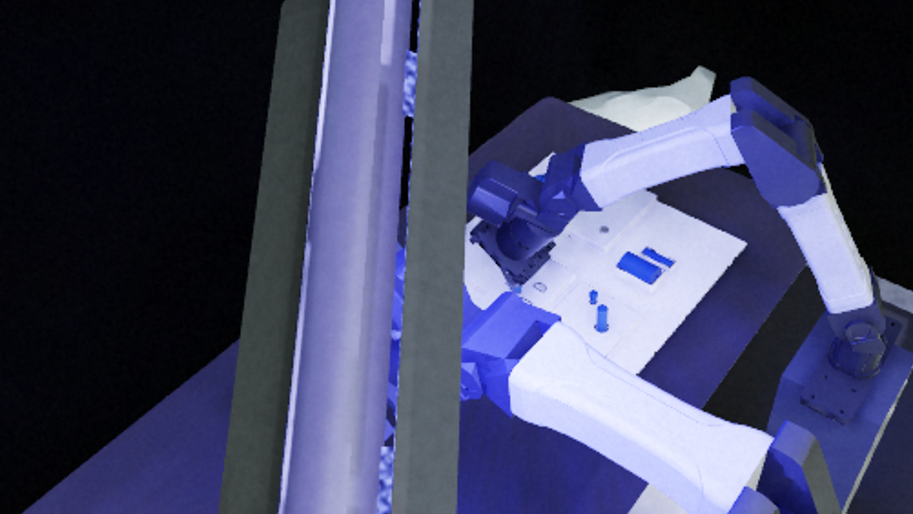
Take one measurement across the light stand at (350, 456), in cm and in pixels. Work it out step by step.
True size ≈ 11.5 cm
Edge pixels: (227, 434), (457, 475)
Size in pixels = √((457 − 227)² + (475 − 434)²) = 234 px
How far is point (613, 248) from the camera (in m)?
1.324
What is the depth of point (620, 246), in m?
1.327
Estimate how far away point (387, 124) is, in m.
0.423
